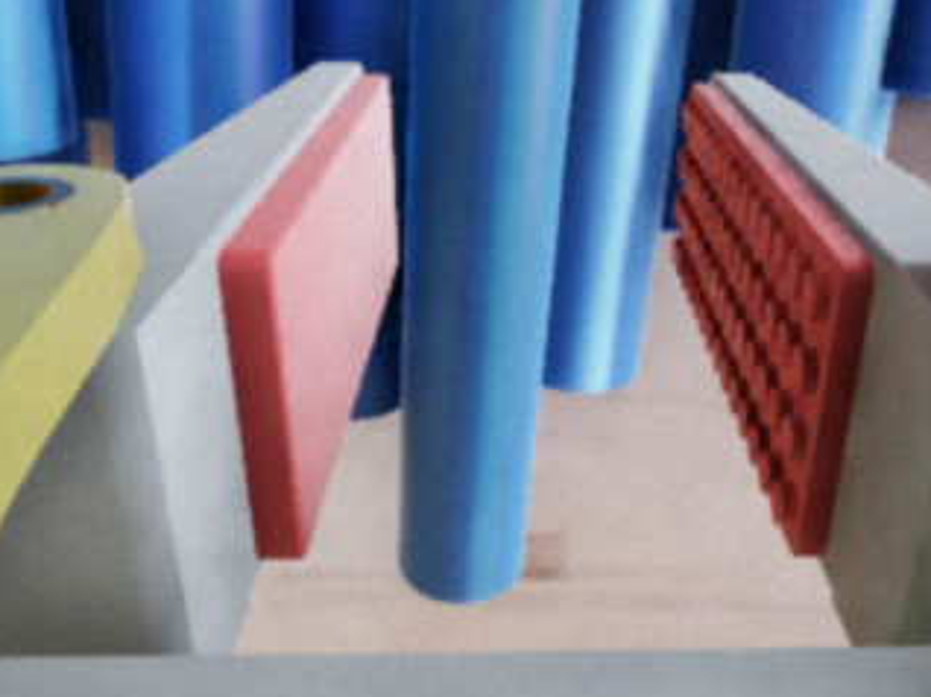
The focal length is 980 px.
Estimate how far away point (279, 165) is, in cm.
6.9
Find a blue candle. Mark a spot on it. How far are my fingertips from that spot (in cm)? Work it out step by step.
Where the fingertips would meet: pixel (536, 179), depth ~ 10.9 cm
Blue candle: pixel (499, 13), depth ~ 12.6 cm
Ahead = object depth - fingertip depth = 12.6 - 10.9 = 1.7 cm
Right of the fingertips ~ -0.6 cm
Down from the fingertips ~ -2.5 cm
Distance = sqrt(ahead**2 + right**2 + down**2) = sqrt(1.7**2 + (-0.6)**2 + (-2.5)**2) = 3.1 cm
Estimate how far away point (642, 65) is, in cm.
14.4
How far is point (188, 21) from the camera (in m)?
0.120
